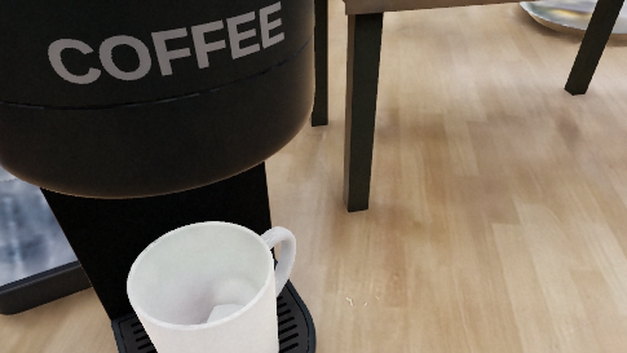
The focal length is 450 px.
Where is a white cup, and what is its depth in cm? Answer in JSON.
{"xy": [189, 283], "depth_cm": 27.6}
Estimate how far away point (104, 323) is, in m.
0.34
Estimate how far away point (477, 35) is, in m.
0.76
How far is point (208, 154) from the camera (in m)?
0.13
